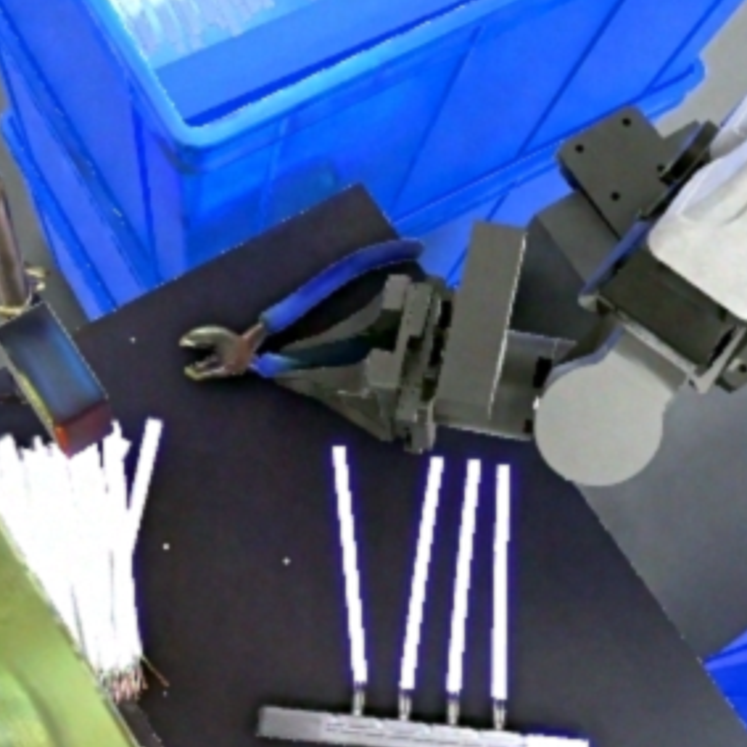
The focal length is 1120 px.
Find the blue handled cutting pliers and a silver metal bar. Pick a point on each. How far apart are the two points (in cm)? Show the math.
Blue handled cutting pliers: pixel (233, 357), depth: about 67.8 cm
Silver metal bar: pixel (270, 721), depth: about 63.0 cm
Difference in the image plane: about 21.1 cm
Depth difference = 67.8 - 63.0 = 4.8 cm
Straight-line distance = sqrt(difference in the image plane^2 + depth difference^2) = sqrt(21.1^2 + 4.8^2) = 21.6 cm
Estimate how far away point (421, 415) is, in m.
0.574
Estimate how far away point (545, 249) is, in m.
0.754
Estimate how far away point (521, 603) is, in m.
0.674
